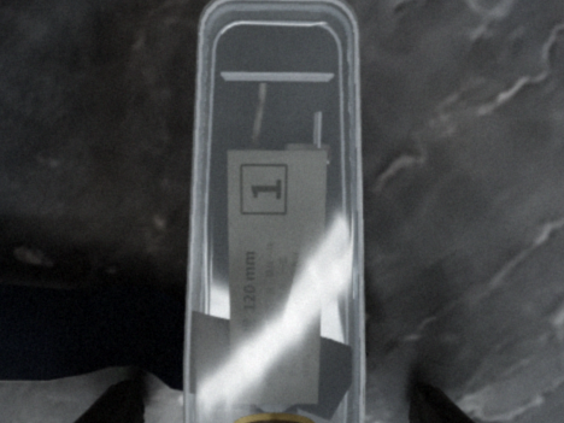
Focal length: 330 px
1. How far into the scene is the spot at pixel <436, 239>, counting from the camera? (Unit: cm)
9 centimeters, roughly.
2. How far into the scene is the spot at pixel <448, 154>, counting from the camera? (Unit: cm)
8 centimeters, roughly.
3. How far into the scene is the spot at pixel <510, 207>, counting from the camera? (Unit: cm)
9 centimeters, roughly.
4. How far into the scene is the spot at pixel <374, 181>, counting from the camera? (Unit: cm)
8 centimeters, roughly.
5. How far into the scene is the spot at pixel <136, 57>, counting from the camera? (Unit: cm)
7 centimeters, roughly.
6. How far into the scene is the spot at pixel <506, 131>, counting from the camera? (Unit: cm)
8 centimeters, roughly.
